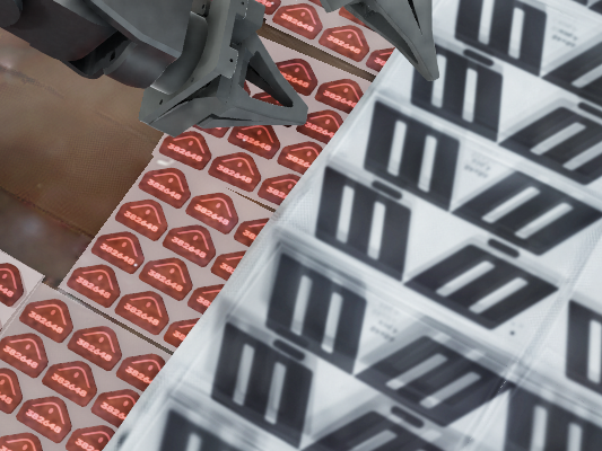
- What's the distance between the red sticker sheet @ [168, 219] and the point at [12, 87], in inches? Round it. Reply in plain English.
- The red sticker sheet @ [168, 219] and the point at [12, 87] sit about 6 inches from each other.
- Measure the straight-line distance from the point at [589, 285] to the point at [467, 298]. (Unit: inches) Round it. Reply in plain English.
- The straight-line distance between the point at [589, 285] and the point at [467, 298] is 3 inches.
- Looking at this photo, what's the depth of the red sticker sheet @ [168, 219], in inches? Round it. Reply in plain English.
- Along the camera's viewing axis, the red sticker sheet @ [168, 219] is 44 inches out.
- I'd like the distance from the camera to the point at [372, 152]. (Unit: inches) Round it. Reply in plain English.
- The depth of the point at [372, 152] is 44 inches.
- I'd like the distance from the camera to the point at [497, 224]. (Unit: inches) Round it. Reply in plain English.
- From where the picture was taken, the point at [497, 224] is about 43 inches away.
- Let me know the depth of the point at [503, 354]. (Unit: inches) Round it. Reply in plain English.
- The camera is separated from the point at [503, 354] by 41 inches.
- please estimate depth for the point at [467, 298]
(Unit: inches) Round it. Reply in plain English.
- The camera is separated from the point at [467, 298] by 42 inches.
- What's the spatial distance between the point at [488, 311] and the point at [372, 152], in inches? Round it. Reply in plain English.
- Measured point to point, the point at [488, 311] and the point at [372, 152] are 6 inches apart.
